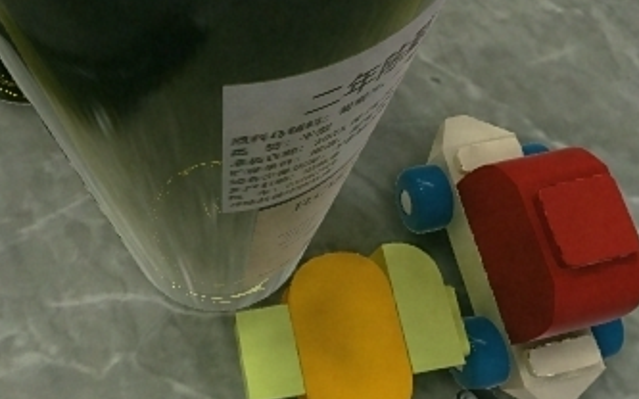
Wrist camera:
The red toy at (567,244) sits 18.2 cm from the camera.
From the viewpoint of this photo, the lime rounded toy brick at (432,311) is 20.9 cm away.
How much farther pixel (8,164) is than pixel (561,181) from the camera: 3.9 cm.
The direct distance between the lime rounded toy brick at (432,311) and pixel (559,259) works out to 4.7 cm.
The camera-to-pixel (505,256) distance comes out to 20.6 cm.
